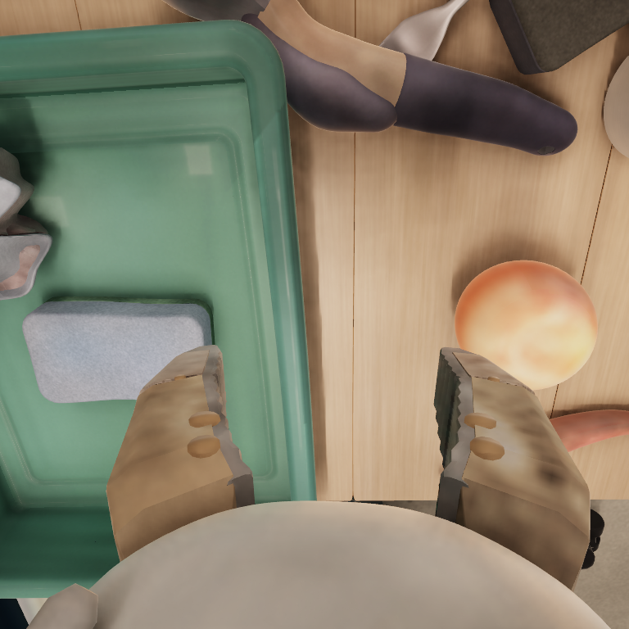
<question>Report pixel column 278, row 12's offset above or below the gripper's aim line in the end effector's frame.
(A) down: 13 cm (B) up: 13 cm</question>
<answer>(B) up: 13 cm</answer>
<question>How far to the side of the end effector does the round orange fruit lie?
(A) left: 11 cm (B) right: 11 cm</question>
<answer>(B) right: 11 cm</answer>
<question>In which direction and by how much should the end effector translate sideways to align with pixel column 278, row 12?
(A) left: 2 cm (B) right: 2 cm</question>
<answer>(A) left: 2 cm</answer>
<question>What lateral offset separates pixel column 89, row 326 from the gripper's fingertips?
(A) left: 14 cm (B) right: 14 cm</question>
<answer>(A) left: 14 cm</answer>
<question>How far is pixel column 395, row 402 from the end effector fingertips?
(A) 35 cm (B) 18 cm</question>
<answer>(B) 18 cm</answer>
<question>Along the gripper's pointing direction, how far is the fingertip plane from pixel column 278, row 12?
(A) 2 cm (B) 8 cm (C) 4 cm (D) 18 cm</question>
<answer>(B) 8 cm</answer>
<question>Along the approach axis, how far is the round orange fruit ahead of the jaws?
(A) 4 cm (B) 6 cm</question>
<answer>(B) 6 cm</answer>
